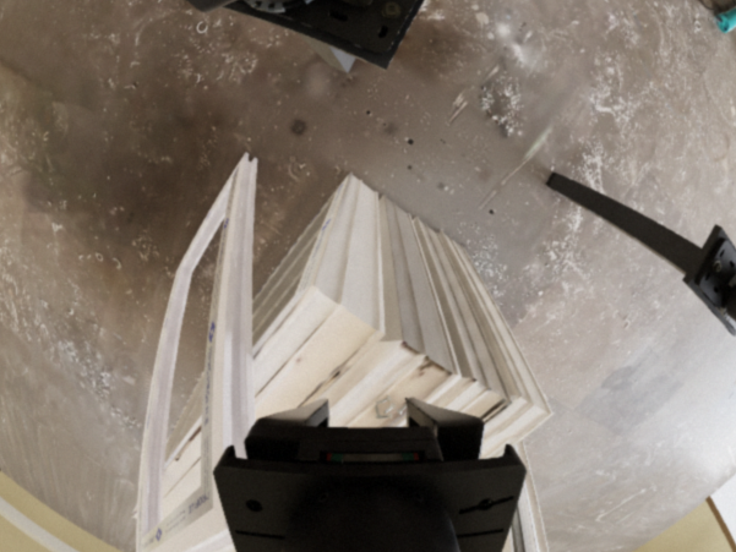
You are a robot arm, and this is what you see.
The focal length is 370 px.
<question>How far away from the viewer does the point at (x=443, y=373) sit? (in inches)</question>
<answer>About 15.1 in from the camera.</answer>
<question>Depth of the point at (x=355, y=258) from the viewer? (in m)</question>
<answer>About 0.469 m.</answer>
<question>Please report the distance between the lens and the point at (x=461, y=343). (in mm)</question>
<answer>It's 447 mm away.</answer>
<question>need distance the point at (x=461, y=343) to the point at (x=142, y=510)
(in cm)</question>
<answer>That's roughly 56.1 cm.</answer>
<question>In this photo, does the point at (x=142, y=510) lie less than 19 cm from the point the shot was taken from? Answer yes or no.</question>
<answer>no</answer>
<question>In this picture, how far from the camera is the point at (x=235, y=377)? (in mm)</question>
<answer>I'd say 357 mm.</answer>
